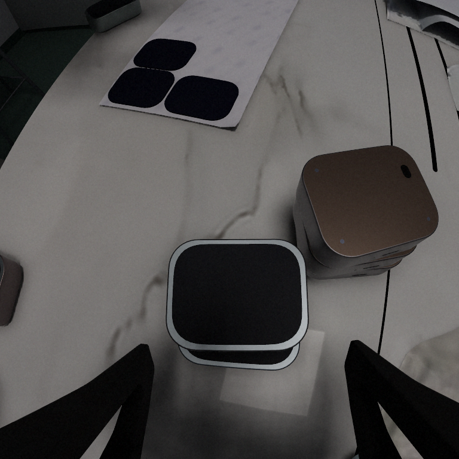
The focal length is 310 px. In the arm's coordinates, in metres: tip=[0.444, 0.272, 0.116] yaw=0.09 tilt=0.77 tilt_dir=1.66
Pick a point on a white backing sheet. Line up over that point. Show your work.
White backing sheet: pixel (229, 40)
Where the gripper would land: (247, 354)
Error right in the picture ≈ -0.018 m
Error up in the picture ≈ 0.248 m
Picture right, in the arm's axes = (cos(yaw), sin(yaw)) = (cos(0.09), sin(0.09)) = (0.996, 0.090)
Picture up, in the arm's axes = (-sin(yaw), cos(yaw)) = (-0.090, 0.996)
Move = error right * picture right + error up * picture up = -0.018 * (0.996, 0.090) + 0.248 * (-0.090, 0.996) = (-0.040, 0.245) m
Goal = tip + move = (0.444, 0.272) + (-0.040, 0.245) = (0.404, 0.517) m
Length of the move = sqrt((-0.040)^2 + 0.245^2) = 0.248 m
Lined up to begin with (within 0.02 m)? 0.248 >= 0.02, so no
